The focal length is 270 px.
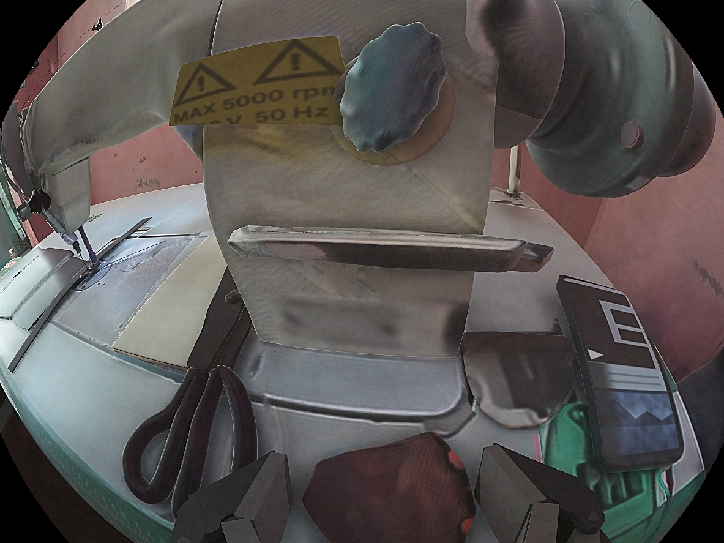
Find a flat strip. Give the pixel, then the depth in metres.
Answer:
(67, 289), 0.190 metres

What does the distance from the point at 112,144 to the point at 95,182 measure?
1142mm

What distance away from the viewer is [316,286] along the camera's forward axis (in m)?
0.124

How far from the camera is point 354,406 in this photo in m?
0.126

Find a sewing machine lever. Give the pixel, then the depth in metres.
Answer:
[488, 256], 0.079 metres

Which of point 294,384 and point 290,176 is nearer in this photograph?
point 290,176

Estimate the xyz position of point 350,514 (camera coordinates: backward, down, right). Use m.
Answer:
(-0.072, 0.089, -0.004)

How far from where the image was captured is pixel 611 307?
0.149 meters

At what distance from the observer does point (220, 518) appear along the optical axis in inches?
1.69

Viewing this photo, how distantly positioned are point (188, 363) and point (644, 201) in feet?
2.935

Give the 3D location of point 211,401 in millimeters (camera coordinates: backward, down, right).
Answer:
(-111, 65, -76)

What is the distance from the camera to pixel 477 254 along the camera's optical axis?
7.9 cm

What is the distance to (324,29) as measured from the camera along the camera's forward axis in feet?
0.211

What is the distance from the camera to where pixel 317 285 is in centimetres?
12.4

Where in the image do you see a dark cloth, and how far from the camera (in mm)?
[535,376], 125 mm

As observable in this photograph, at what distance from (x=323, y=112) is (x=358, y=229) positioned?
0.144 feet

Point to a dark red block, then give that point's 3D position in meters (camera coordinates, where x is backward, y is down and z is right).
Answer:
(354, 509), at (-0.073, 0.087, -0.003)

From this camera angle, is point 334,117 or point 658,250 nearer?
point 334,117

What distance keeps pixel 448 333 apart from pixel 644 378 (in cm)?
14.8

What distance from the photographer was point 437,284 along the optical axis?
0.117m

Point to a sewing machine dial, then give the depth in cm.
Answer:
[399,115], 5.4 cm

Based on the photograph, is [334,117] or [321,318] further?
[321,318]

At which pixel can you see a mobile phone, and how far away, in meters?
(614,358), 0.114 meters
